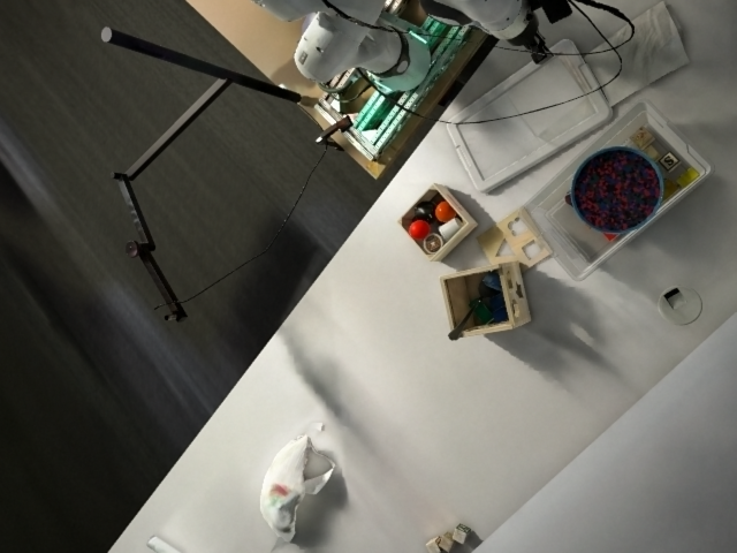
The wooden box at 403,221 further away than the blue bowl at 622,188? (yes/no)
yes
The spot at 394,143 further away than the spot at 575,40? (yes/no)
yes
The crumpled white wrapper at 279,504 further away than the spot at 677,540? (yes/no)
yes
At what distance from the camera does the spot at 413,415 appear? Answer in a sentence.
The spot at 413,415 sits about 5.4 feet away.
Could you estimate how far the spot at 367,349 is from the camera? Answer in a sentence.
I'd estimate 5.6 feet.
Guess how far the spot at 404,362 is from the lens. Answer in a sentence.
Its depth is about 5.4 feet.
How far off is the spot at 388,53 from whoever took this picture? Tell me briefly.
5.0 feet.
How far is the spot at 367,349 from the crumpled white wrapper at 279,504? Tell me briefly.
Estimated: 1.6 feet.
